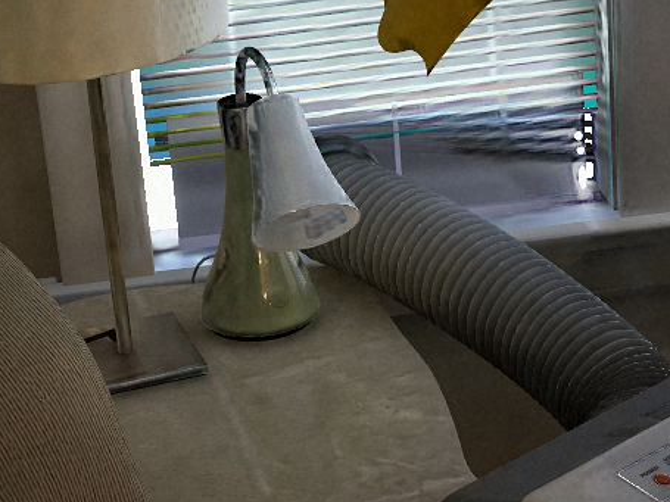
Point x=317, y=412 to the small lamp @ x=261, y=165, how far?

Approximately 27 centimeters.

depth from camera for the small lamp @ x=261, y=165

Approximately 276 centimeters.

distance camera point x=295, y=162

Approximately 274 centimeters.

